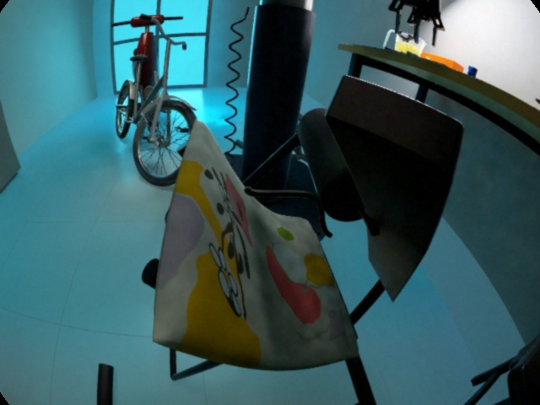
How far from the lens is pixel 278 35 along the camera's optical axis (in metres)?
0.425

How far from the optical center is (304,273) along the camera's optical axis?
303 mm

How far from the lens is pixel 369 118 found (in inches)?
3.01

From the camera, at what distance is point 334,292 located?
29.4cm

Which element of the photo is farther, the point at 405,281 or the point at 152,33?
the point at 152,33

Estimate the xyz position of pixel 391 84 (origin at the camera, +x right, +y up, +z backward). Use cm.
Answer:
(70.9, 68.5, -106.9)

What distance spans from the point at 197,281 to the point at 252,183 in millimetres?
241

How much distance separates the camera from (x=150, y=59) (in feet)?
4.692

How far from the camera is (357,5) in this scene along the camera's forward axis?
1179 millimetres

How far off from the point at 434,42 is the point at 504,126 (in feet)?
1.211

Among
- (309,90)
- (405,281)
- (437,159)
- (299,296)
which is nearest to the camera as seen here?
(437,159)

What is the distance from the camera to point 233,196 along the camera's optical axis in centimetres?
24.9

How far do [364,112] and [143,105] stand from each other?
61.33 inches

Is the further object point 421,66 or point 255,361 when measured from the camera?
point 421,66

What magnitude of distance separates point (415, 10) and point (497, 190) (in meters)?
0.683

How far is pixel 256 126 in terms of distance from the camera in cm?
58.5

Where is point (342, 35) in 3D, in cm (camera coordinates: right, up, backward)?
(60.5, 138.9, -146.3)
